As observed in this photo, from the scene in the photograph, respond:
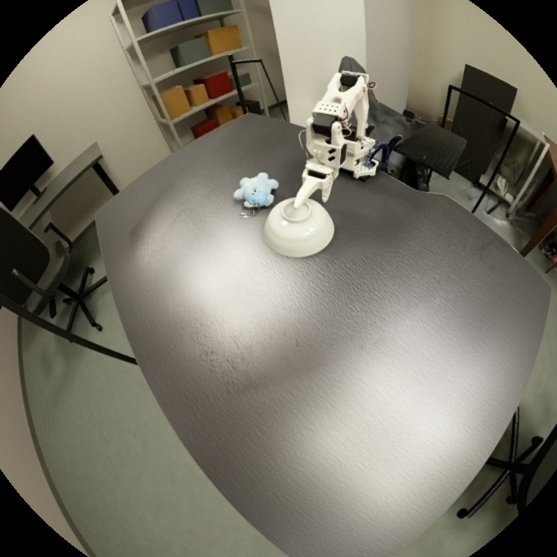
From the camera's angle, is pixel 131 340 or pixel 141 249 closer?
pixel 131 340

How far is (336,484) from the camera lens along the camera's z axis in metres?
0.23

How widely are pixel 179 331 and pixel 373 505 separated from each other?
1.389 ft

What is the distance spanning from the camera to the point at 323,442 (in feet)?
0.86

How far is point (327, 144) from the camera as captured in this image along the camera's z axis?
1.028ft

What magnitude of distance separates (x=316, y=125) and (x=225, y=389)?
42.3 centimetres

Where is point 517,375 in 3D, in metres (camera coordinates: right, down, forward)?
(0.425, 0.172, 0.229)

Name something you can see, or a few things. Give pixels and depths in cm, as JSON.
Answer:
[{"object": "light blue doll", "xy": [257, 191], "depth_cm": 45.8}, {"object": "white bowl", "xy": [282, 238], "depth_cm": 39.7}]

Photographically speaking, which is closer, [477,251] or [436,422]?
[436,422]

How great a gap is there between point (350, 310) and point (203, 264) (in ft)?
0.94

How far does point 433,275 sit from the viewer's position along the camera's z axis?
0.35 metres

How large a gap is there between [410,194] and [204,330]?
20.56 inches

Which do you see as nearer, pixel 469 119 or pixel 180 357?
pixel 180 357

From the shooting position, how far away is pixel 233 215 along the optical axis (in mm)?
492

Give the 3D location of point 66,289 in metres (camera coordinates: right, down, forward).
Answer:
(-1.473, 0.073, 1.139)

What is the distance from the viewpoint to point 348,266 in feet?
1.27

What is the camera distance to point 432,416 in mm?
246

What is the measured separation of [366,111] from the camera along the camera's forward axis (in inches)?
13.52
